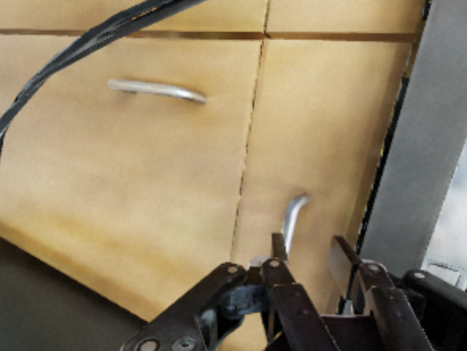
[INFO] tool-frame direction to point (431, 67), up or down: up
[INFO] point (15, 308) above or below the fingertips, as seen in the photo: below
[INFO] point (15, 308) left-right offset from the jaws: 36 centimeters to the left
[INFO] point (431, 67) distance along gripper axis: 2 centimeters
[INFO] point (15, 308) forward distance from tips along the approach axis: 16 centimeters
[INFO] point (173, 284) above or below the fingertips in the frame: below
